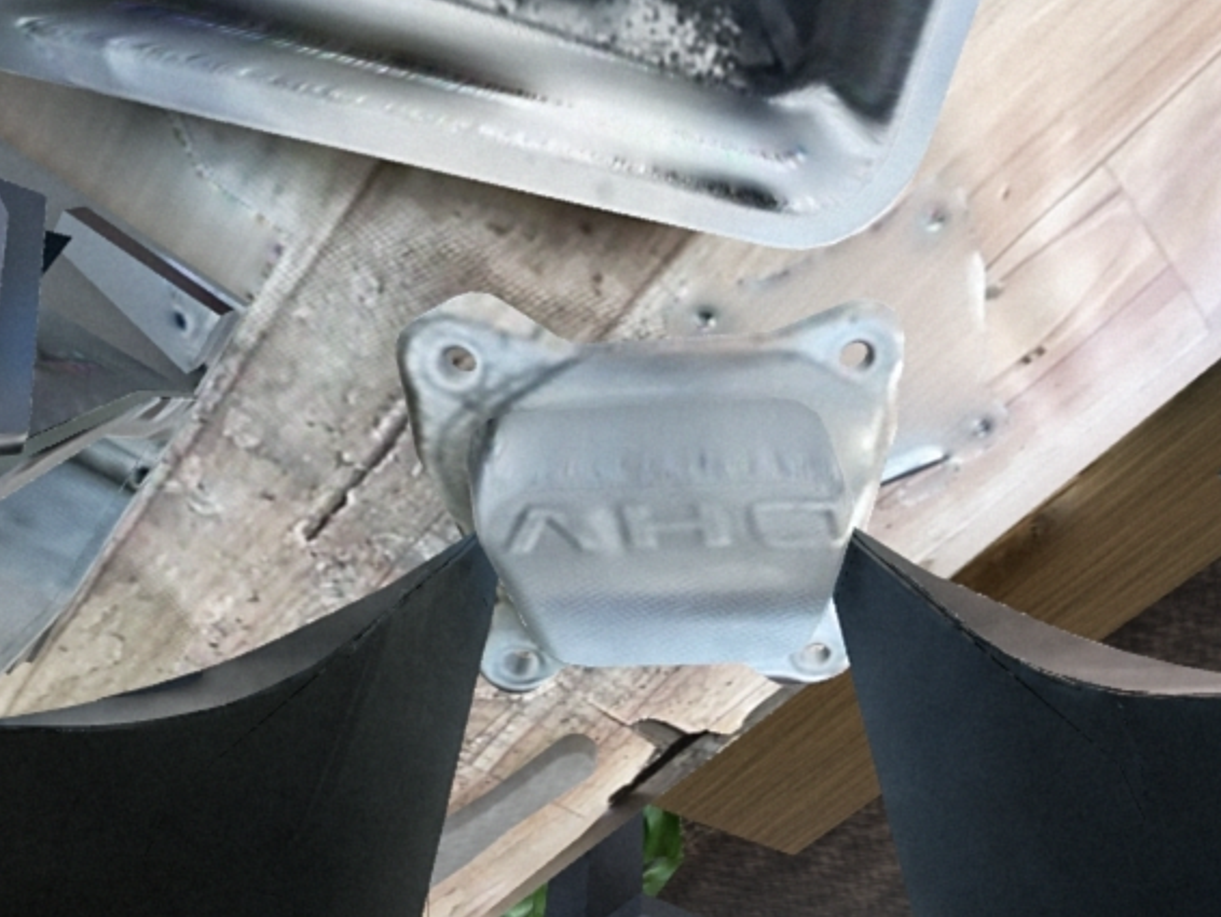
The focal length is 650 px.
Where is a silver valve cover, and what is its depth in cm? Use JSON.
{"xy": [678, 529], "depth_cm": 12.2}
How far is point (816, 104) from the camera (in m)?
0.184
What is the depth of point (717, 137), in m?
0.187
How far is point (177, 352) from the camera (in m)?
0.199
